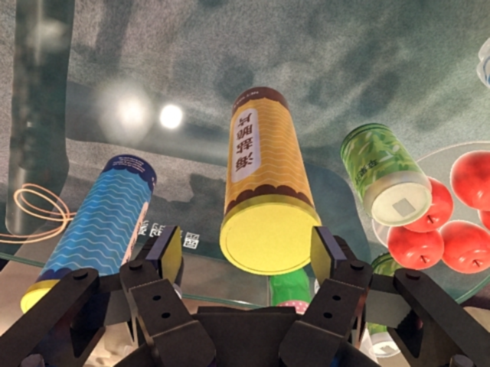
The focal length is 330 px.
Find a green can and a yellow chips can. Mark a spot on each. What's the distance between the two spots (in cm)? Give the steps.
Green can: pixel (388, 170), depth ≈ 30.8 cm
Yellow chips can: pixel (253, 223), depth ≈ 21.0 cm
Gap across the image ≈ 13.5 cm
Depth gap = 30.8 - 21.0 = 9.8 cm
Distance = √(gap across the image² + depth gap²) = √(13.5² + 9.8²) = 16.7 cm
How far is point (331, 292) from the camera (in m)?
0.10
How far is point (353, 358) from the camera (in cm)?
8.3
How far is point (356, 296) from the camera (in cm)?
9.8
